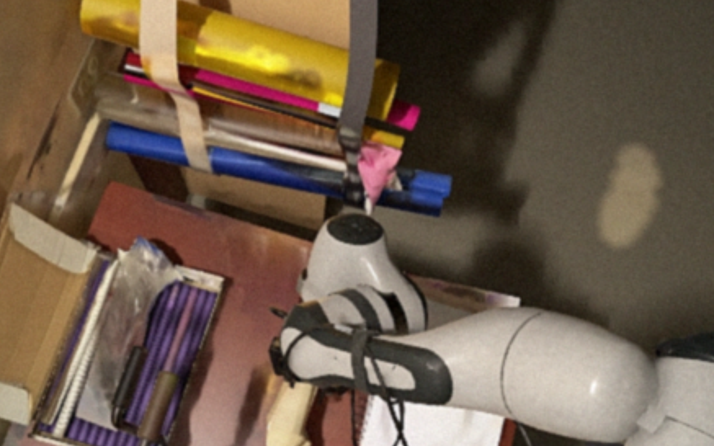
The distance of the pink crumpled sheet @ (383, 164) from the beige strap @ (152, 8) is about 0.40 m.
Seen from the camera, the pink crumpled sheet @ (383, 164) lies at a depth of 1.22 m.
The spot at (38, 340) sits 1.18 m from the camera.
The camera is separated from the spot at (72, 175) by 1.29 m.
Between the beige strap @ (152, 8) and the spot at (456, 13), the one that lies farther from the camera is the spot at (456, 13).
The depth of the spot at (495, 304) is 1.32 m.
